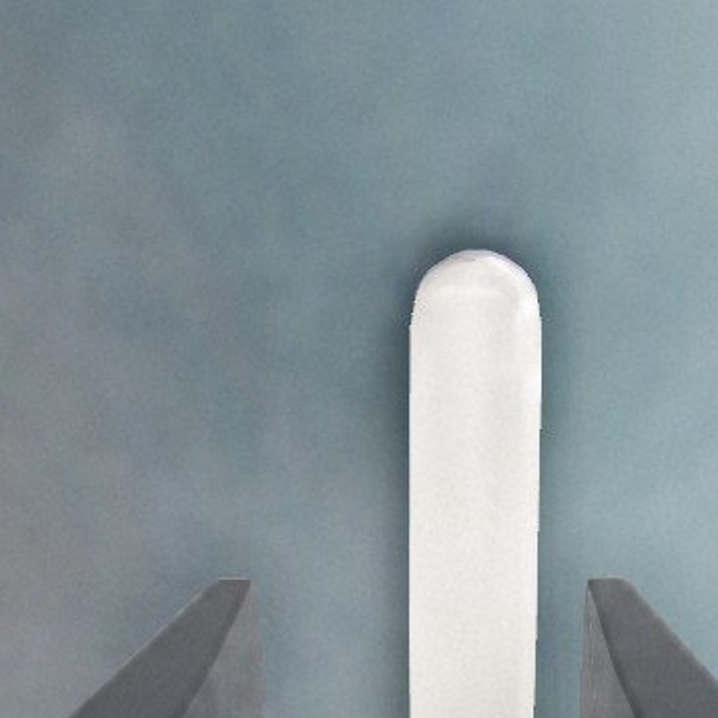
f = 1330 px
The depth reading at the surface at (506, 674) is 11.6 cm.
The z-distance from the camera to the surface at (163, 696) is 7.8 cm.
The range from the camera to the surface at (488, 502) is 10.7 cm.
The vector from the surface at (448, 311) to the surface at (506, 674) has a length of 3.6 cm.
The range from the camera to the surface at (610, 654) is 8.2 cm.
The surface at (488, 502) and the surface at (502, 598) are 1.0 cm apart.
